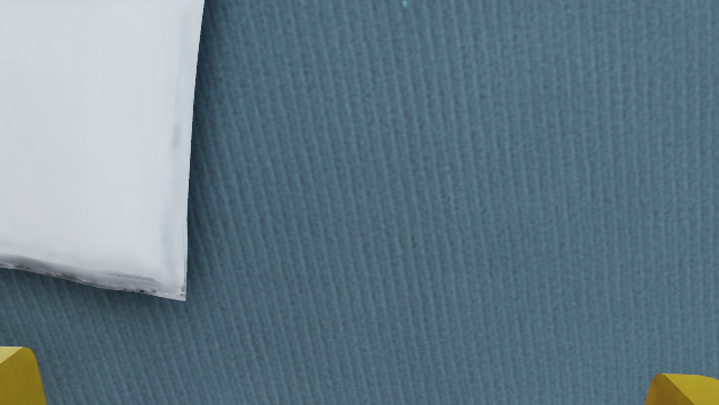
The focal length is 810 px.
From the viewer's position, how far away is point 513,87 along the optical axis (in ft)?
0.466

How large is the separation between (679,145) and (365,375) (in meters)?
0.074

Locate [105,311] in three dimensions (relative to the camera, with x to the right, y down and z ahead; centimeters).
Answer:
(-4.9, 2.1, 15.6)

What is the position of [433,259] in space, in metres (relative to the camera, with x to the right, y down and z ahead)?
(0.014, 0.011, 0.154)

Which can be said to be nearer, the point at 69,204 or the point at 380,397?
the point at 69,204

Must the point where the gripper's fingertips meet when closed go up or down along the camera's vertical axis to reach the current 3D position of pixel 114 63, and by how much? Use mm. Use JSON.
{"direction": "up", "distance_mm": 43}

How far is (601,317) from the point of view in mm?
160

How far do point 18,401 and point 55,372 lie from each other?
0.245 feet

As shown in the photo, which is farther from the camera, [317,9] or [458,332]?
[458,332]

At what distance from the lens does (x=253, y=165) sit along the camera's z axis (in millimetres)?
146

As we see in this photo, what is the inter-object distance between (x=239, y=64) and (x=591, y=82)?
6.1 centimetres

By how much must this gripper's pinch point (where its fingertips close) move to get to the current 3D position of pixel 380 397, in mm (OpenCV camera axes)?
(7, 17, 70)

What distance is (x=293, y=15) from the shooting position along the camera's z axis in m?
0.136

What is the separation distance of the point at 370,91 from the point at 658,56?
5.0cm

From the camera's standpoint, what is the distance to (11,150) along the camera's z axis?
0.401 feet

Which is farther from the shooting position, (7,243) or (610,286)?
(610,286)

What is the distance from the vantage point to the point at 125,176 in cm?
12.5

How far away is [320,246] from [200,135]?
0.030m

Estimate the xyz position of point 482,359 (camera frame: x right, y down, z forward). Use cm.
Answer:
(2.5, 3.2, 16.3)

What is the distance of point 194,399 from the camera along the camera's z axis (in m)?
0.165

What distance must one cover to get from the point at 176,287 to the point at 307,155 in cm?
3.3

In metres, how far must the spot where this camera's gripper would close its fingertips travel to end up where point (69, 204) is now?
0.057

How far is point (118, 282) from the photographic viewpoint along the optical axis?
0.464 feet

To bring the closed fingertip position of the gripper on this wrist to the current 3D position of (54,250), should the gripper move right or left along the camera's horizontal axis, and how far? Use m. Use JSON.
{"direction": "left", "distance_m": 0.046}

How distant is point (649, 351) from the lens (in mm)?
163
